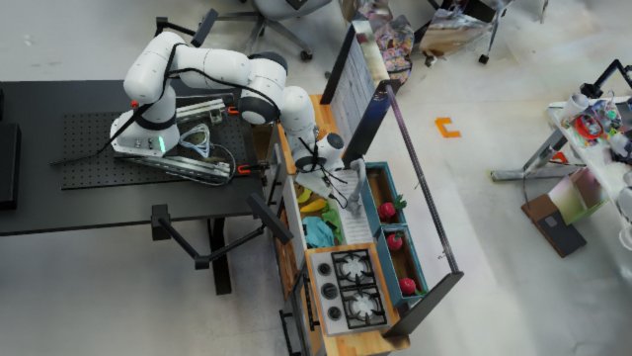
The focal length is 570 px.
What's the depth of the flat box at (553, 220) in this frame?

Somewhere near 10 feet.

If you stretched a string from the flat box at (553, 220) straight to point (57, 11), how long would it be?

Roughly 10 feet.

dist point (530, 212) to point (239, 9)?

Around 7 feet.

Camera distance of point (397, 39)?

11 feet or so.

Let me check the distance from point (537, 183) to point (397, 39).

I'd say 4 feet.

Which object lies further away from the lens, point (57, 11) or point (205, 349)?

Point (57, 11) lies farther out.

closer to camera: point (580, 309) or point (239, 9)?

point (580, 309)

